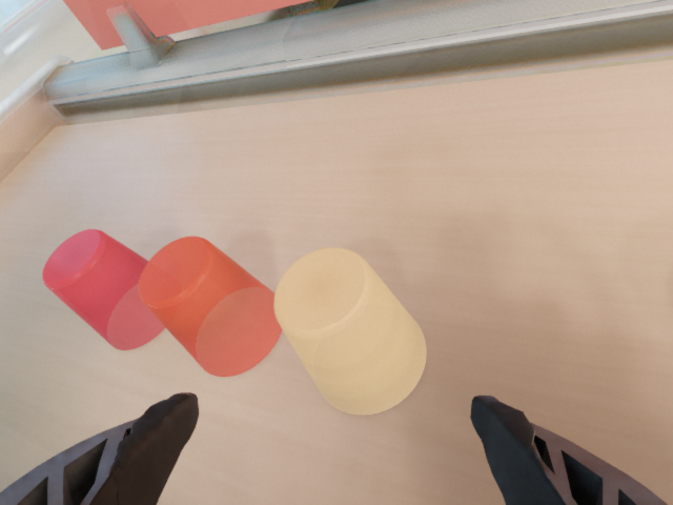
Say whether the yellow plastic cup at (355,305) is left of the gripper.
no

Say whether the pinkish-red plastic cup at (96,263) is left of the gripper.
yes

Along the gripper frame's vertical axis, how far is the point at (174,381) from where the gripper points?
down: 11.2 cm

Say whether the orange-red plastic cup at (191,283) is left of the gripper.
yes

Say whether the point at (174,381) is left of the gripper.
yes

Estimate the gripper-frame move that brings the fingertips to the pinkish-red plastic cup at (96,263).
left: 17.3 cm, down: 2.4 cm and forward: 20.1 cm

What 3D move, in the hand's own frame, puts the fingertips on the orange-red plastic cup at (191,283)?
left: 8.4 cm, down: 1.6 cm and forward: 14.3 cm

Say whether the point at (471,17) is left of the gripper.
no

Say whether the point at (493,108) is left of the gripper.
no

